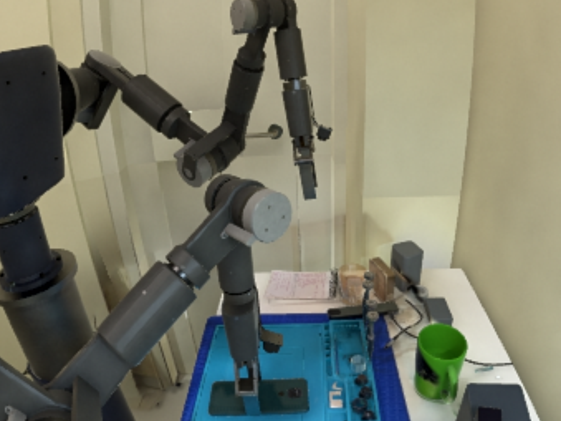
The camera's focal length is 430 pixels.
How long is the green container at its longest point? In centimeters, please. Return JSON. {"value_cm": 13.0}
Please report the distance between the lens and the green container. In centimeters, please. Return JSON. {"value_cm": 64.9}
open gripper how much for the green container? In centimeters, please. Return JSON. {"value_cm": 8.0}
